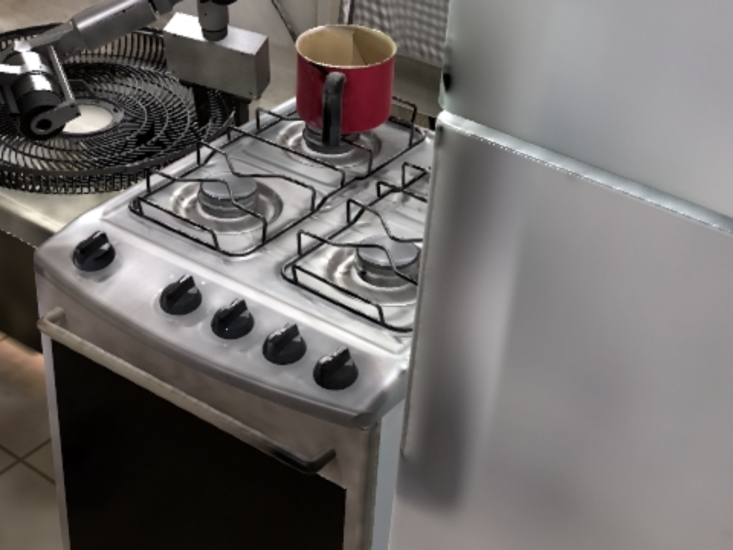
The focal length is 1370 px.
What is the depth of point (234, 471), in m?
1.608
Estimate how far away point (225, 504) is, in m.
1.649
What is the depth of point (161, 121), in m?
2.125
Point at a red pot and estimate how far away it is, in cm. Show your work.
Location: (348, 101)
Opposite edges: (296, 85), (392, 85)
Size in pixels = 392 − 296 = 96 px
Actual size ≈ 12.7 cm
Distance from the camera = focal length × actual size ÷ size in pixels = 1370 × 12.7 ÷ 96 = 181.2 cm
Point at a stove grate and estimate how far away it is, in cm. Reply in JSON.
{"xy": [413, 181], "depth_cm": 179.9}
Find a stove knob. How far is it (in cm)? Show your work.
Location: (228, 317)
Opposite edges: (212, 331), (250, 312)
Size in pixels = √((250 − 212)² + (331 − 312)²) = 42 px
Actual size ≈ 4.7 cm
Distance from the camera = focal length × actual size ÷ size in pixels = 1370 × 4.7 ÷ 42 = 153.3 cm
